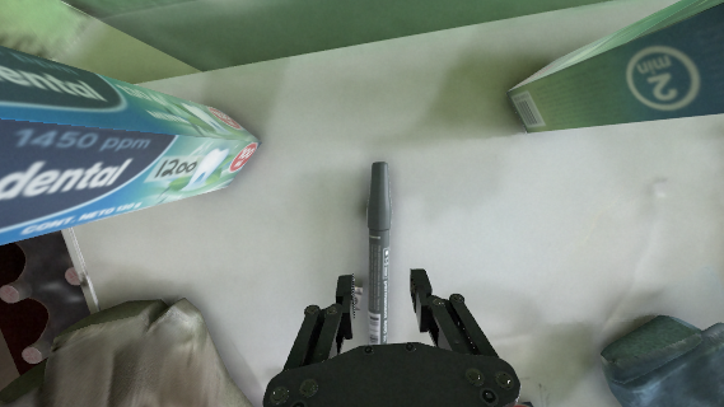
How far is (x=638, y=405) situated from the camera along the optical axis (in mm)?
204

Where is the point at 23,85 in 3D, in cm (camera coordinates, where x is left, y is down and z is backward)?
(7.8, -2.7, -7.4)

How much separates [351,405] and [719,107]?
151 millimetres

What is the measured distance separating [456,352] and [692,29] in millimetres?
129

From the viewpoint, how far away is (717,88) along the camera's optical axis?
8.3 cm

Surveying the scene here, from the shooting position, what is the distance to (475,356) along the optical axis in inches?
4.39

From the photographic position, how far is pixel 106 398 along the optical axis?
0.179m

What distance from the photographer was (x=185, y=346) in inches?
8.16

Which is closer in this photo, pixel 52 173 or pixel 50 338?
pixel 52 173

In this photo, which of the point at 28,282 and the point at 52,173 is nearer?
the point at 52,173

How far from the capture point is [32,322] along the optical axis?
126.2 centimetres

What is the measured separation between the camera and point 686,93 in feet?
0.301

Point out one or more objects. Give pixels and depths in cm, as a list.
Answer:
- dark grey marker cap (383, 204): 19.3 cm

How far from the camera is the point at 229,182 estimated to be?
0.677 feet

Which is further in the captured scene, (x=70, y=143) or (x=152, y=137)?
(x=152, y=137)

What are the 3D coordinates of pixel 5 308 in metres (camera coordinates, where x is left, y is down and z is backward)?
(1.388, 0.411, -1.255)

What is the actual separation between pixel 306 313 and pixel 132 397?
0.418ft

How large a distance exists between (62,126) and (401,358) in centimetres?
12.1
